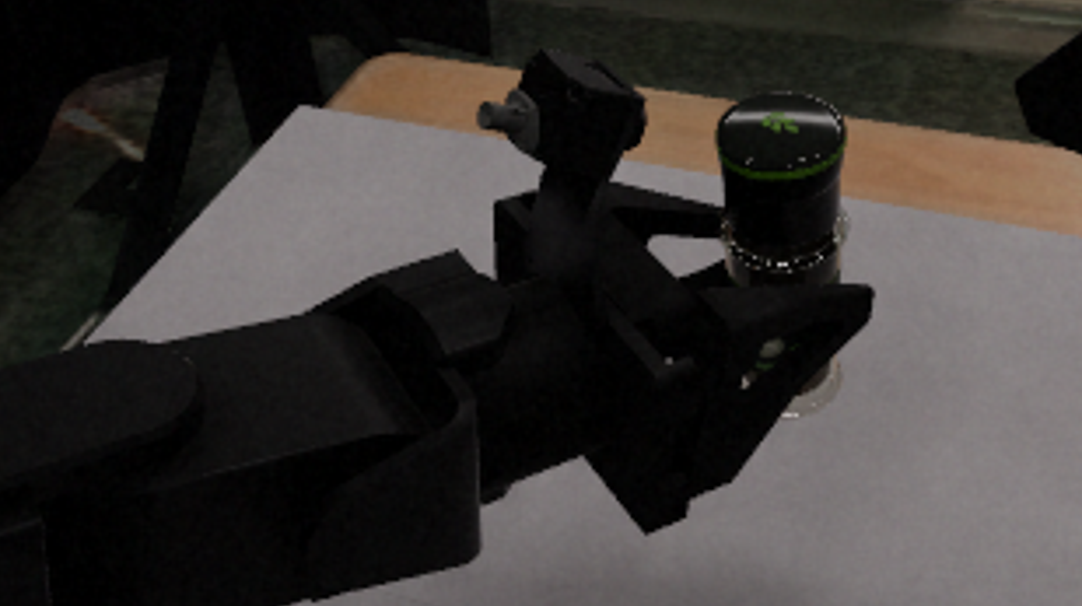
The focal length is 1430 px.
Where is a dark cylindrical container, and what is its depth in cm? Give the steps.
Position in the image: (796, 134)
Opposite edges: (725, 190), (840, 186)
Size in the image = sqrt((840 - 725)**2 + (190 - 186)**2) = 115 px
Physical size ~ 3.5 cm
Distance from the camera = focal length * physical size / size in the image = 1430 * 3.5 / 115 = 43.5 cm
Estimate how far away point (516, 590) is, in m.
0.570
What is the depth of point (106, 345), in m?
0.375
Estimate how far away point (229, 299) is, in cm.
72.0
